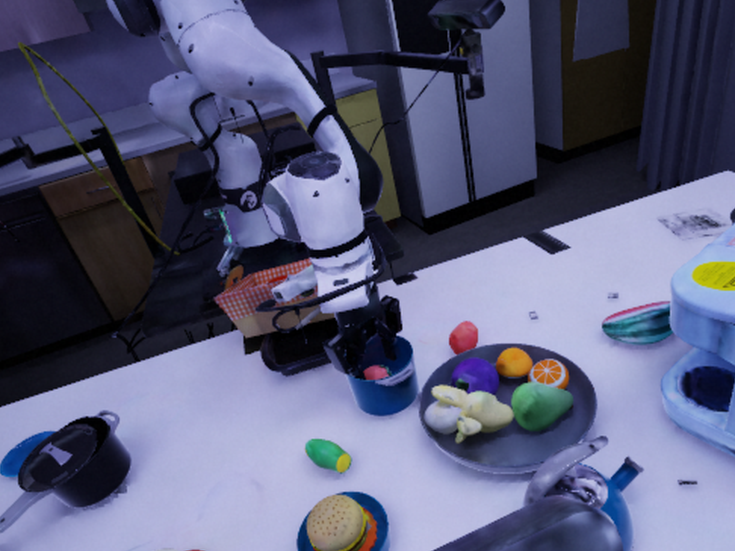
Question: Is the toy hamburger seen at (345, 539) less than 400 mm out from the lens?
Answer: no

Question: How much farther from the camera is point (294, 135) than the black pot seen at (96, 474) in mm?
Answer: approximately 1213 mm

Question: Guess how far the blue kettle seen at (546, 480) is from the lens. Answer in mm.
Answer: approximately 525 mm

